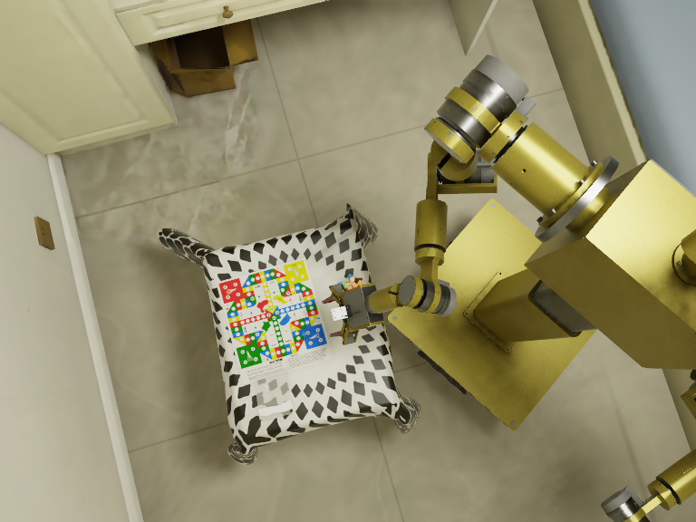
- i need the depth for the clear plastic packaging @ (277,389)
- ~1.66 m
- Find the depth of the surface at (529,260).
- ~1.23 m
- I need to know: is the surface at (369,290) nearer the camera than the game board sheet @ (272,332) is?
- Yes
- How far is the wall power socket @ (48,241) from me, looking through this camera?
- ~1.94 m
- Which of the surface at (94,100) and the surface at (15,7) is the camera farther from?
- The surface at (94,100)
- At what distance from the camera does the surface at (540,338) appear?
- ~1.61 m
- Tell me how far into the scene the surface at (249,308) sits, measured from the camera.
- ~1.69 m
